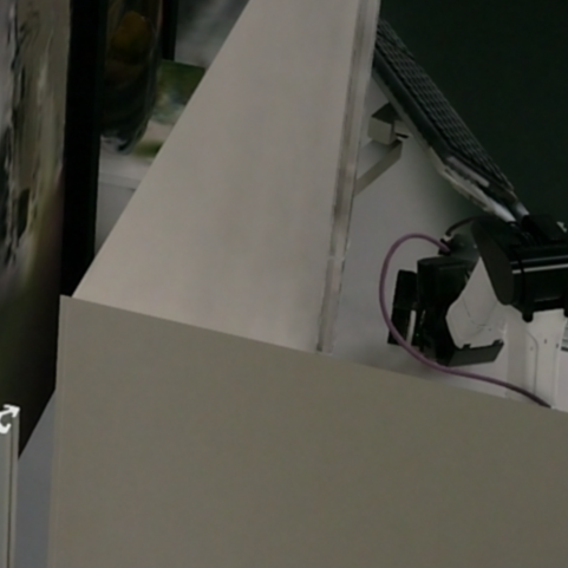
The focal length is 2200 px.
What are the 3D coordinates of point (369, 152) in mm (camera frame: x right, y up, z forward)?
(111, 171, 2878)

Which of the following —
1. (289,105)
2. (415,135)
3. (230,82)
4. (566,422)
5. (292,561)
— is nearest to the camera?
(566,422)

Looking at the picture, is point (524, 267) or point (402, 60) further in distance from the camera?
point (402, 60)

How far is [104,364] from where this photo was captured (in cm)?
156.9

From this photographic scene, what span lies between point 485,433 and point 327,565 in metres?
0.180

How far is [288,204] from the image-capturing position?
2.359 m

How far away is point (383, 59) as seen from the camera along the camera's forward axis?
9.368 ft

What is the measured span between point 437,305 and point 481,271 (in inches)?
6.04

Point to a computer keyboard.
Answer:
(470, 156)

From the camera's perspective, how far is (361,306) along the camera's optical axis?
306.6cm

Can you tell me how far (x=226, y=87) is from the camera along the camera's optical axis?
192.4cm

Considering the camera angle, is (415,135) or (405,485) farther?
(415,135)

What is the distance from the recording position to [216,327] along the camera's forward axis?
2.083 metres

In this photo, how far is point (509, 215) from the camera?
2.798 meters

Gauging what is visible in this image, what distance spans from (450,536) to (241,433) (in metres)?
0.167

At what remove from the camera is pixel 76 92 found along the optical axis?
3.711 m

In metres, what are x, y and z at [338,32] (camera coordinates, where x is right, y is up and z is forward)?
(0.061, 0.283, 2.477)

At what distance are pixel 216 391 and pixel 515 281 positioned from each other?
0.963 meters
